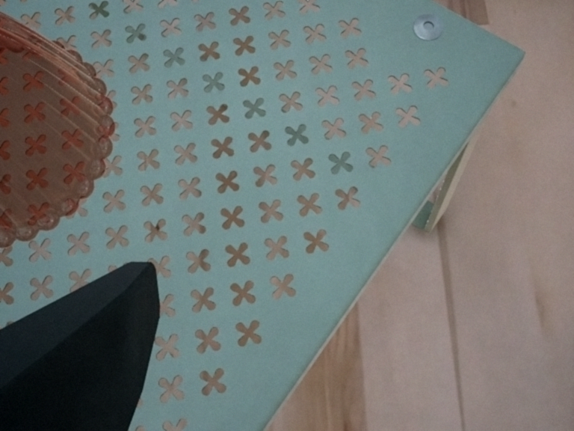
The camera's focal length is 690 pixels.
- The surface at (x=531, y=316) vs the surface at (x=14, y=365): how much deeper into the scene is the first?
- Around 26.1 cm.
- Taking 9 cm as the threshold, is the pale green shelf at (x=299, y=326) beyond it from the camera?
- Yes.
- Which one is farther, camera-wise: the surface at (x=300, y=313) or the surface at (x=146, y=7)?
- The surface at (x=146, y=7).
- how far past the surface at (x=26, y=390) is the surface at (x=500, y=64), depth-wise
- Around 13.8 cm.
- Give me the depth of the surface at (x=519, y=51).
- Around 21.4 cm.
